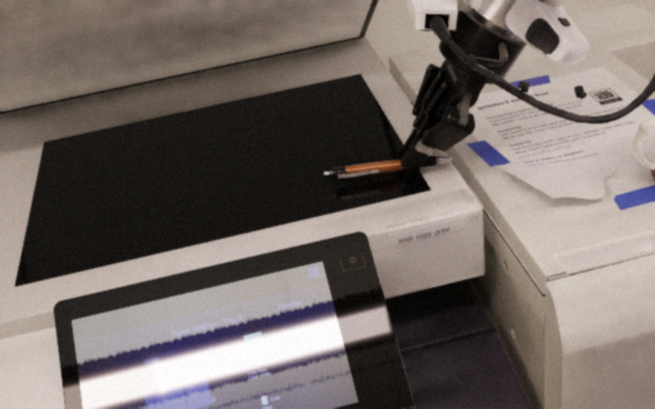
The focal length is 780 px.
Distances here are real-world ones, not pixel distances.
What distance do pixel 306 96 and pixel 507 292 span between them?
1.256 ft

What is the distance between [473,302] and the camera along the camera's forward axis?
90.2cm

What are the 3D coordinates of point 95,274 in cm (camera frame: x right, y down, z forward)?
(-23.2, 7.0, 77.6)

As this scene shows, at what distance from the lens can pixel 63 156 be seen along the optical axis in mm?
989

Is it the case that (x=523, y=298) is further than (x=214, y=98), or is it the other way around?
(x=214, y=98)

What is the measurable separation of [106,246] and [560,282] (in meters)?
0.455

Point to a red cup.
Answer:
(638,139)

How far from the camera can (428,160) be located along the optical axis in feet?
2.748

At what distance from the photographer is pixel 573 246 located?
734 mm

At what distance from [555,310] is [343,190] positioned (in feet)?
0.853

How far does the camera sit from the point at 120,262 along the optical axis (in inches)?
30.98

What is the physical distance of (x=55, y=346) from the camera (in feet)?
2.367

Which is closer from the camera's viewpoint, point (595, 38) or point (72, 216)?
point (72, 216)

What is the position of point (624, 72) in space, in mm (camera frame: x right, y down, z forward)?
(384, -171, 1003)

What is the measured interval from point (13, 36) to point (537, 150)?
593 mm

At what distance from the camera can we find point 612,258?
737 millimetres

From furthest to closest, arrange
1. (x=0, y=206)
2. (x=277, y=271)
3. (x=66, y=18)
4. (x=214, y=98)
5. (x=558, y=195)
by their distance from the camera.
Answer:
(x=214, y=98), (x=0, y=206), (x=66, y=18), (x=558, y=195), (x=277, y=271)

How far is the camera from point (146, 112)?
1063 millimetres

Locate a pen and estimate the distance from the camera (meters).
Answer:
(366, 169), 0.838 meters
